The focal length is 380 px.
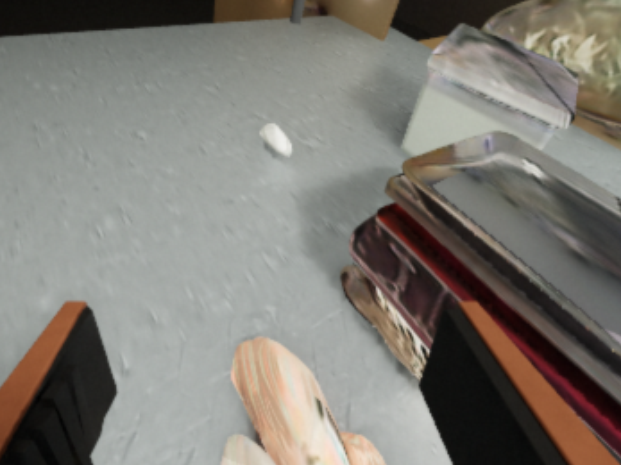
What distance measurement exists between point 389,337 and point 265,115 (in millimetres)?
468

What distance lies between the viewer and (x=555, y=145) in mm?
861

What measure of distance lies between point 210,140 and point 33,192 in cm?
27.4

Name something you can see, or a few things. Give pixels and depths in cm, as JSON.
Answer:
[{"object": "shallow metal pan", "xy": [548, 217], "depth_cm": 40.7}]

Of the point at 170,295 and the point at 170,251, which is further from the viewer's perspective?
the point at 170,251

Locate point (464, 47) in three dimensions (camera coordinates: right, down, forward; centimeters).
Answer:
(23.8, -29.4, 64.0)

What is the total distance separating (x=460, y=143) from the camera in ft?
1.452

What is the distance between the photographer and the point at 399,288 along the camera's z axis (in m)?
0.386

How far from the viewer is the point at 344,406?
371mm

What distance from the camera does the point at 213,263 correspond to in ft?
1.456

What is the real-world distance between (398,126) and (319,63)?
0.934 feet

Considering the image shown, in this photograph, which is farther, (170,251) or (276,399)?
(170,251)

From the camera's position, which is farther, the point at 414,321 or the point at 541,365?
the point at 414,321

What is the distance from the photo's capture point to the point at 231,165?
579mm

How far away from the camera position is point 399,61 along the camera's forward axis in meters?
1.030

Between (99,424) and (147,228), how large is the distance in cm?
41.5

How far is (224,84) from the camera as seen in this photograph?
75.2cm

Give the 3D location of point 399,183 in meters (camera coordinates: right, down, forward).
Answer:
(0.086, -0.050, 0.397)
